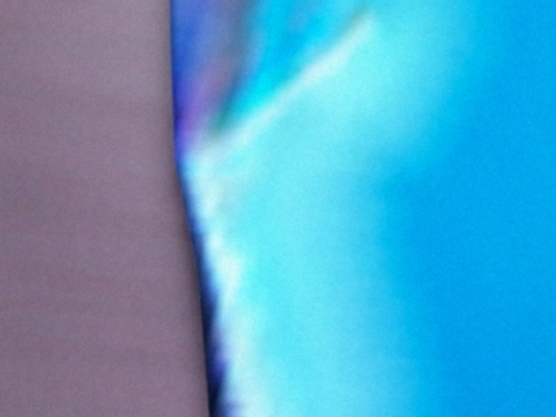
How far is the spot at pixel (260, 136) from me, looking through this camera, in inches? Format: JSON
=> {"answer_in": 7.5}
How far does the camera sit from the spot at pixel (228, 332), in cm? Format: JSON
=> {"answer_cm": 18.9}
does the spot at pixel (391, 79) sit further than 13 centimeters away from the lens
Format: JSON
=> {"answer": true}
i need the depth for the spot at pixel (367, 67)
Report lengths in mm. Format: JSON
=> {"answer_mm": 192}
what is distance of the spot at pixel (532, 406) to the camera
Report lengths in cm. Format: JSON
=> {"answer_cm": 19.2}
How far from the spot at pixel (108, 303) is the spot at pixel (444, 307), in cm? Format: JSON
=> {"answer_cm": 4.8}
